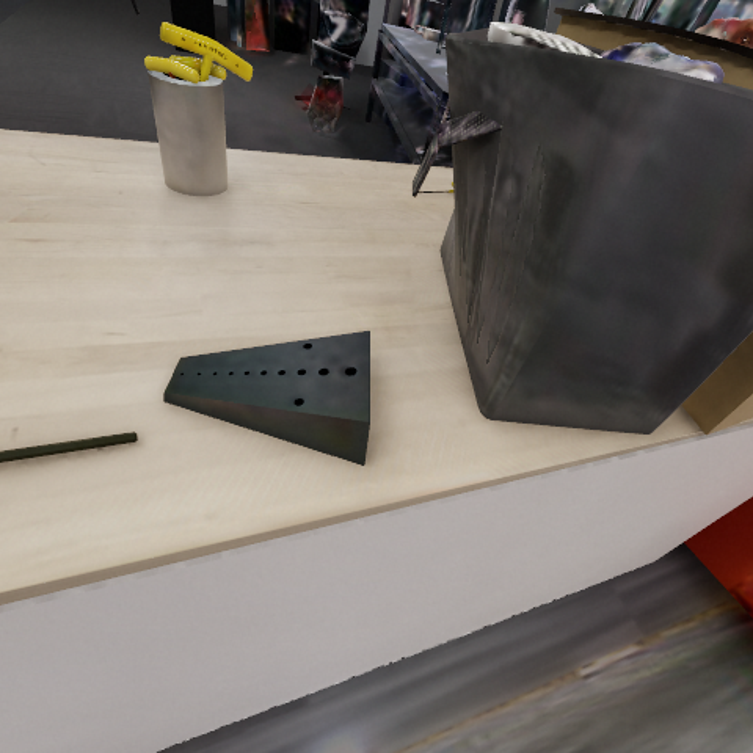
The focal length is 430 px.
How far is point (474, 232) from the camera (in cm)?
43.7
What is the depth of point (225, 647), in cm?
48.9
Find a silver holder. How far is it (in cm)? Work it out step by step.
Position in the image: (189, 112)
Edge pixels: (157, 133), (225, 130)
Span in the image = √((225 - 157)² + (133 - 130)²) = 68 px
Real span ≈ 9.9 cm
Depth = focal length · real span / span in the image = 430 · 9.9 / 68 = 62.6 cm
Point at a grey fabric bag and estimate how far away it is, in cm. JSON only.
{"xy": [629, 311], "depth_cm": 37.3}
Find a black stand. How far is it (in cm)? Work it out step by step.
Position in the image: (276, 385)
Edge pixels: (163, 398), (369, 398)
Span in the image = 369 - 163 = 206 px
Real span ≈ 19.4 cm
Depth = focal length · real span / span in the image = 430 · 19.4 / 206 = 40.5 cm
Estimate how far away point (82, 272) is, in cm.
51.1
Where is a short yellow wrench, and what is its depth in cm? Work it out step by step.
Position in the image: (171, 65)
Edge pixels: (144, 59), (198, 78)
Span in the image = √((198 - 144)² + (78 - 59)²) = 57 px
Real span ≈ 8.0 cm
Depth = focal length · real span / span in the image = 430 · 8.0 / 57 = 60.4 cm
